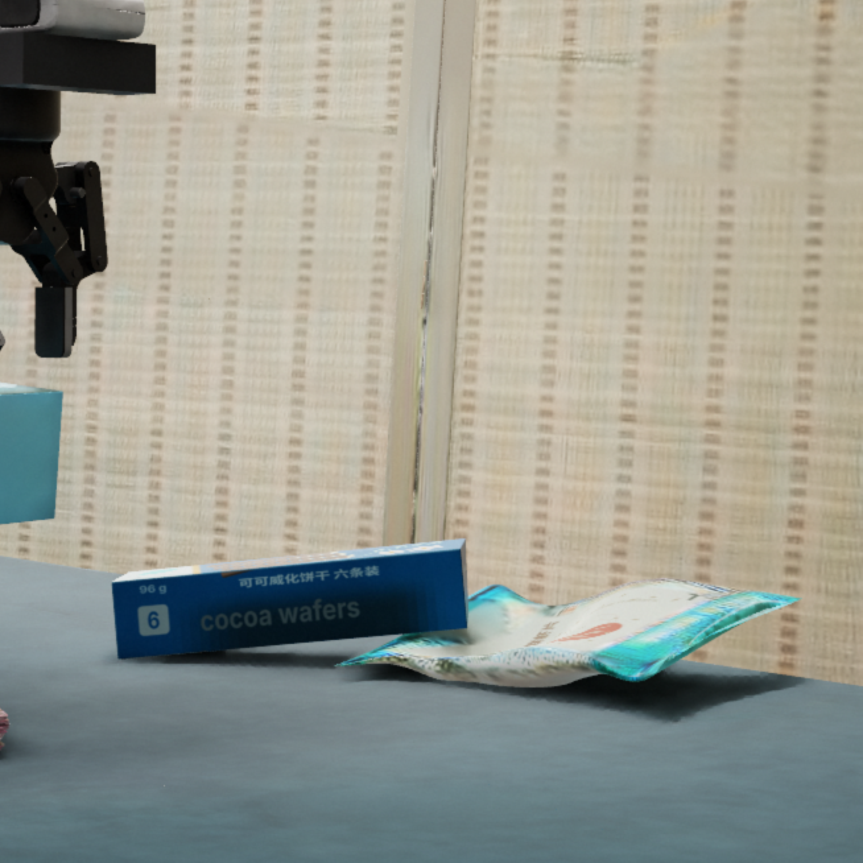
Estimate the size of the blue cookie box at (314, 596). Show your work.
Actual span ≈ 20.7 cm
Edges: (114, 615), (466, 583)
Span in the image = sqrt((466 - 114)^2 + (615 - 583)^2) = 353 px
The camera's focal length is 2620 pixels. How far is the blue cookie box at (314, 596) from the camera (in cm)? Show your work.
Depth = focal length * actual span / span in the image = 2620 * 20.7 / 353 = 153.6 cm
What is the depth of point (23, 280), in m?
2.092
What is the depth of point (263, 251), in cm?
195.5
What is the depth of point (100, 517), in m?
2.034
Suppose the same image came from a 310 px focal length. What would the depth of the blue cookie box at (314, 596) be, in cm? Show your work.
Depth = focal length * actual span / span in the image = 310 * 20.7 / 353 = 18.2 cm
